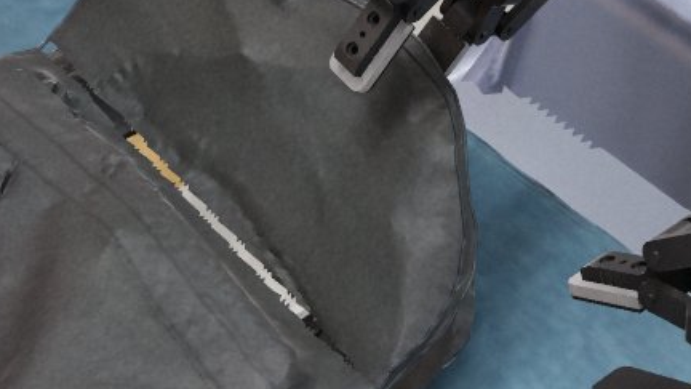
Input: How far off is point x=319, y=100 from whoever took this picture, in centimetres? Tell me briefly.
Output: Roughly 66.4 centimetres.
Input: how far away is point x=287, y=332 from the camera in this shot
(Unit: centimetres) Tell me briefly.
Output: 64.3 centimetres, roughly.
Input: Tell me how far into the scene point x=615, y=359 sits, measured from the camera. (Unit: centimetres) Tell me briefly.
Output: Roughly 73.0 centimetres.
Input: distance camera point x=271, y=18
(Unit: centimetres) Tell me briefly.
Output: Looks like 68.2 centimetres.
